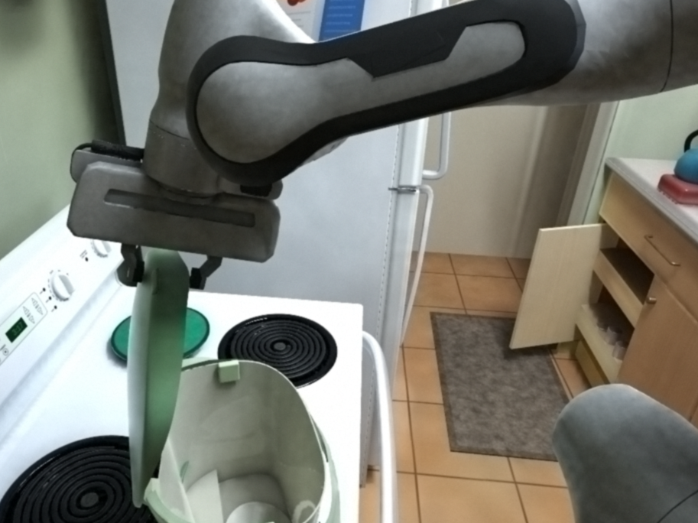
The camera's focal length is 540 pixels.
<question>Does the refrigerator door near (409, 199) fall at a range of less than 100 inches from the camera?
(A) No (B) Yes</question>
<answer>B</answer>
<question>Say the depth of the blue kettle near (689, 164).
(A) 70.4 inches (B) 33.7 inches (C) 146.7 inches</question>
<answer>A</answer>
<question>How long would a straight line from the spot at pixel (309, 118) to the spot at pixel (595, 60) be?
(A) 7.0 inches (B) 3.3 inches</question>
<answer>A</answer>
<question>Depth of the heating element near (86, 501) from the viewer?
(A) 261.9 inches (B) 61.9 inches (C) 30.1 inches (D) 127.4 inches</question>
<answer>C</answer>
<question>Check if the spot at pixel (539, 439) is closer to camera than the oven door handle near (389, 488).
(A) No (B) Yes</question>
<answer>A</answer>
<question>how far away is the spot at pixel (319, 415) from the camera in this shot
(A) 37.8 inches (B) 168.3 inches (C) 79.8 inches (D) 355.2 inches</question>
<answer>A</answer>
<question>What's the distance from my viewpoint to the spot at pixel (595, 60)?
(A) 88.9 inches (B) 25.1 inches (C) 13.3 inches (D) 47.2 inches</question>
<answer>C</answer>
